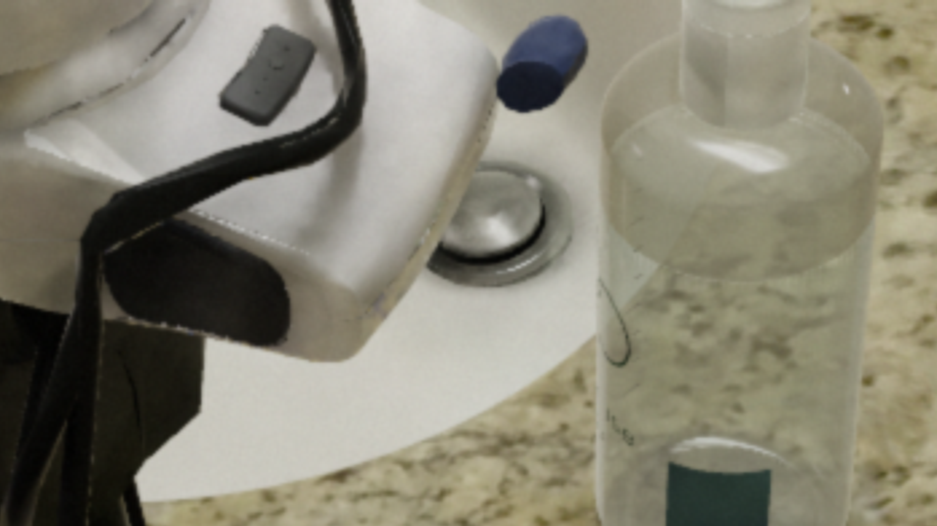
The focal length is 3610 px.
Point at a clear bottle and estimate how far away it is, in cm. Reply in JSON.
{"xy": [742, 229], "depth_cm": 71.7}
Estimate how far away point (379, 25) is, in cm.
57.9
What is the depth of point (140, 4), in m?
0.55
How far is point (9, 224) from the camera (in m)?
0.56
